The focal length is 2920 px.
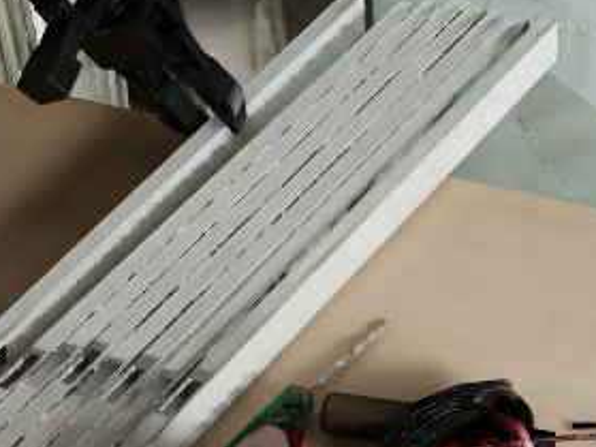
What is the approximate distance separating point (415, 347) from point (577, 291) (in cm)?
16.3

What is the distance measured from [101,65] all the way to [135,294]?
0.270 m

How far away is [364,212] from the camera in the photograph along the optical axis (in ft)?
8.622

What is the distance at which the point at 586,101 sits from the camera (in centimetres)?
301.8

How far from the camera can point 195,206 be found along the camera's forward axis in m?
2.647

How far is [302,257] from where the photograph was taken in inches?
101.86

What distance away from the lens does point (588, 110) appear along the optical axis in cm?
302.2

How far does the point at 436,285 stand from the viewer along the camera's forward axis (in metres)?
2.611

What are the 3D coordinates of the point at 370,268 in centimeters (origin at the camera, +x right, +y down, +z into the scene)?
(6.6, 4.1, 263.6)

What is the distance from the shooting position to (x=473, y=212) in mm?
2696

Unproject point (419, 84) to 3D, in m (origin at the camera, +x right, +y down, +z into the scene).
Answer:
(0.117, -0.133, 2.790)

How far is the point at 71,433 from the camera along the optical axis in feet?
7.881

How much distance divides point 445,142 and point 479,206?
70mm

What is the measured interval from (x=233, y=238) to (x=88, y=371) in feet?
0.704

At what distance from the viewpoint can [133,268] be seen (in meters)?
2.577

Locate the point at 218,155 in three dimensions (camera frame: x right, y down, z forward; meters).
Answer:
(-0.074, -0.064, 2.751)
